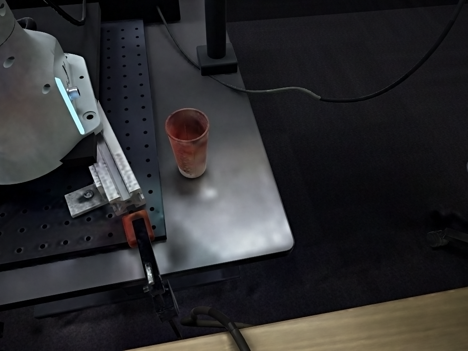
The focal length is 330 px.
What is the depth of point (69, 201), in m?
0.412
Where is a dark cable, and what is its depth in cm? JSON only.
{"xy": [234, 332], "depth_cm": 30.2}
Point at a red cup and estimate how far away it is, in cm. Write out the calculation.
Position in the image: (191, 124)
Edge pixels: (172, 148), (207, 136)
Size in the image = sqrt((207 - 172)^2 + (148 - 136)^2) = 37 px
Actual size: about 4.7 cm
Distance from the camera = focal length * actual size / size in the image = 330 * 4.7 / 37 = 41.9 cm
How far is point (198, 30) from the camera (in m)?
0.645
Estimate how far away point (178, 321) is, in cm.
103.3
